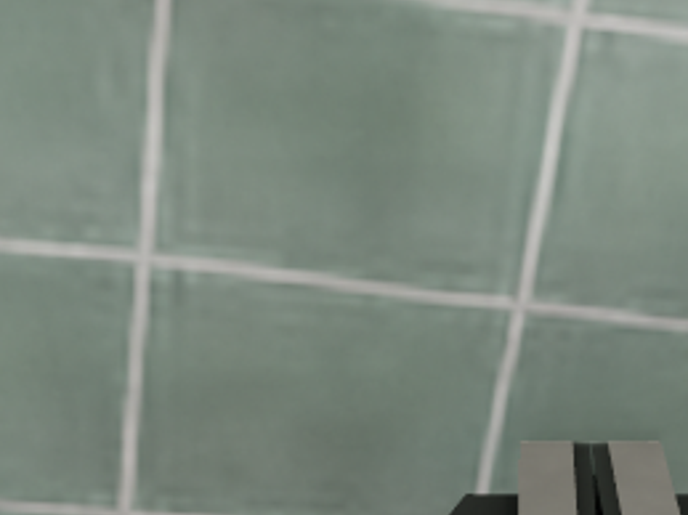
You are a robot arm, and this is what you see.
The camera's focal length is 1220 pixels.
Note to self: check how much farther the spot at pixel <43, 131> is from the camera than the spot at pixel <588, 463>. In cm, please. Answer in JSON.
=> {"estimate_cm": 3.7}
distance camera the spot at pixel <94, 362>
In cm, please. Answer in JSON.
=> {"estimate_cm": 16.2}
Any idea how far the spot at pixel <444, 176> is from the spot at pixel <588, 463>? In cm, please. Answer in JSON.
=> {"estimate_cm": 4.8}
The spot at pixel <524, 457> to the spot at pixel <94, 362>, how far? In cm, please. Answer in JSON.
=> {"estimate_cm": 6.9}
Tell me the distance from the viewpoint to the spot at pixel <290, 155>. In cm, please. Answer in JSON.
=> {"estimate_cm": 14.8}
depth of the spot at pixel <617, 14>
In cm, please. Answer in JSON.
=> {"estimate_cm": 13.9}
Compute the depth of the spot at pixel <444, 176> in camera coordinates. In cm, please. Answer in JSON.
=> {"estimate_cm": 14.9}
